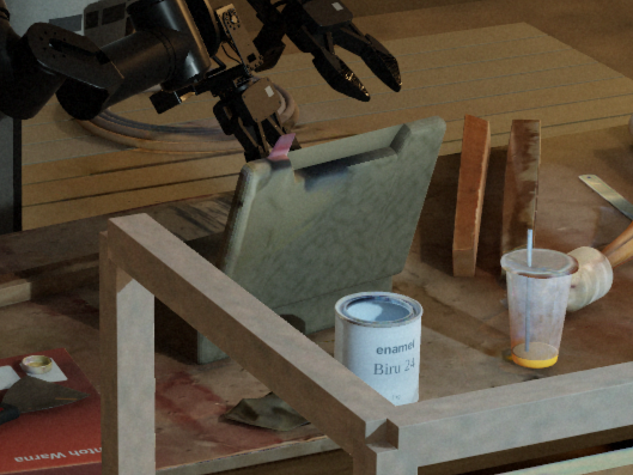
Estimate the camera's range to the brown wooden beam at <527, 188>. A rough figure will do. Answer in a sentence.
The camera is 4.9 m from the brown wooden beam at <527, 188>.
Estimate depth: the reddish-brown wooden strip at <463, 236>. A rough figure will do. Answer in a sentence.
Its depth is about 4.7 m.
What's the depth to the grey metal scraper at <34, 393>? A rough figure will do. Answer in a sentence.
I'd estimate 4.2 m.
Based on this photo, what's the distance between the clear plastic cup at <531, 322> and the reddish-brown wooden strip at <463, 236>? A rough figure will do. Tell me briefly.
Roughly 0.4 m.
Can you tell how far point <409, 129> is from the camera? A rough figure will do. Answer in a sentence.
I'd estimate 4.4 m.
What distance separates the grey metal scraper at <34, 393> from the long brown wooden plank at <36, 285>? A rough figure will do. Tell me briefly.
Somewhere around 0.4 m.
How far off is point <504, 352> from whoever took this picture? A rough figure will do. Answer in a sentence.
It's about 4.4 m away.
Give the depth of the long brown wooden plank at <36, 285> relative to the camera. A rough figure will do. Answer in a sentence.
The depth is 4.6 m.
